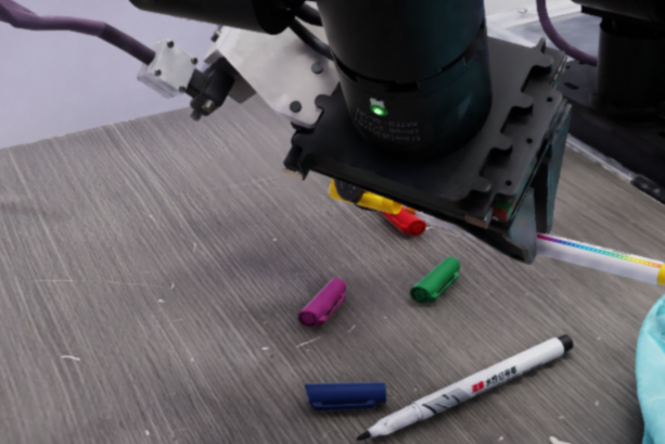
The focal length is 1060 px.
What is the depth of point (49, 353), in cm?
61.8
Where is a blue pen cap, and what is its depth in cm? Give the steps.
Pixel: (375, 394)
Endpoints: (307, 397), (386, 395)
Span in the image = √((386 - 307)² + (397 - 395)²) = 79 px
Real span ≈ 4.0 cm
Distance = focal length × real span / span in the image = 1060 × 4.0 / 79 = 53.7 cm
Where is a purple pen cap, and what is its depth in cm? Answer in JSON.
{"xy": [323, 305], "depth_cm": 61.2}
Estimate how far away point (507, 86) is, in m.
0.420
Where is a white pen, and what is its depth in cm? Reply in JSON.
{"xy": [528, 360], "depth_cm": 55.0}
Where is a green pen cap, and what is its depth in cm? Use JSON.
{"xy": [449, 269], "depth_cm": 63.2}
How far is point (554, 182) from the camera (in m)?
0.462
